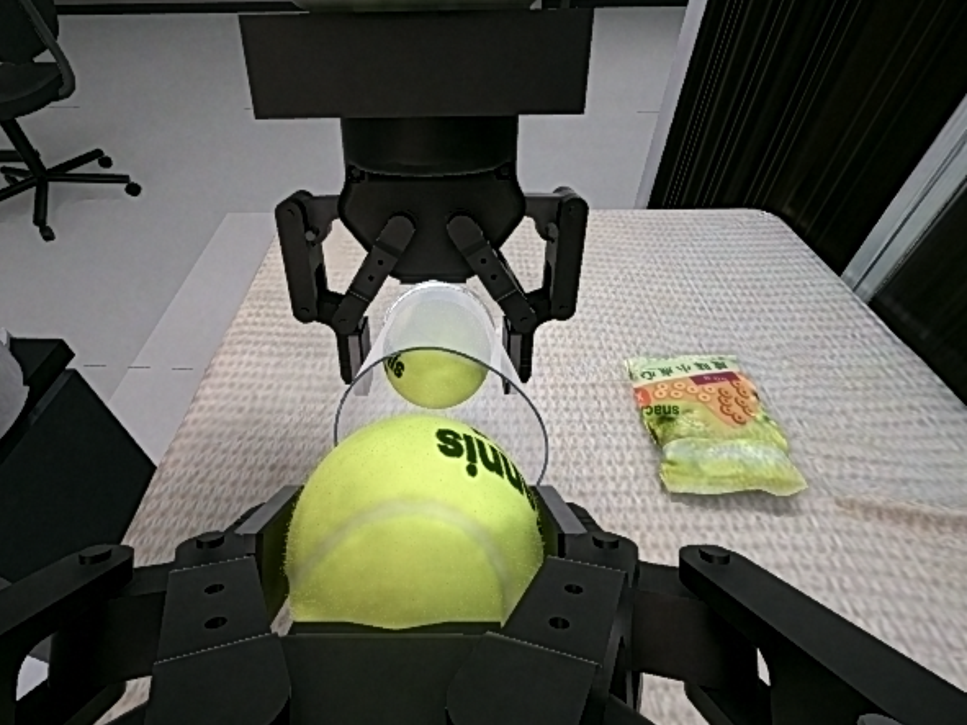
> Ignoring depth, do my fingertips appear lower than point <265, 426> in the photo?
yes
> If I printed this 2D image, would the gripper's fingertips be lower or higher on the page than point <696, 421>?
lower
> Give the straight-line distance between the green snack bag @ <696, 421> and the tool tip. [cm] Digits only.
27.3
